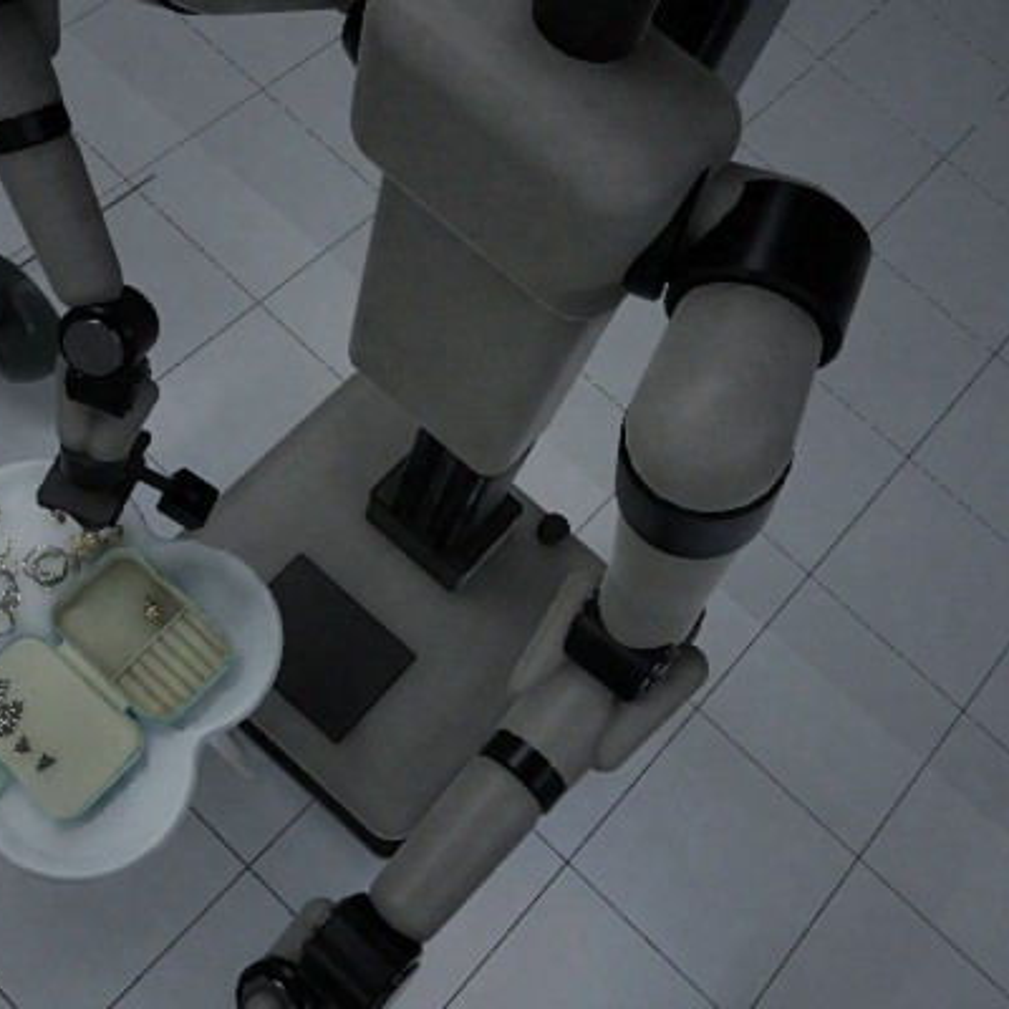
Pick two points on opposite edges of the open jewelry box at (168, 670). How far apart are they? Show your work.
Physical span ≈ 9.7 cm
Opposite edges: (136, 703), (211, 628)
Span in pixels = √((211 - 136)² + (703 - 628)²) = 106 px
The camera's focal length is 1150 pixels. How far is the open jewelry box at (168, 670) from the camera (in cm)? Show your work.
Distance = focal length · physical span / span in pixels = 1150 · 9.7 / 106 = 105.2 cm
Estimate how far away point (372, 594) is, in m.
1.460
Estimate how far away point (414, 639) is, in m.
1.448
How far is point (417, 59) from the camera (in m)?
0.587
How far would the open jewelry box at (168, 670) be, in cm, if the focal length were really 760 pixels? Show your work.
Distance = focal length · physical span / span in pixels = 760 · 9.7 / 106 = 69.5 cm
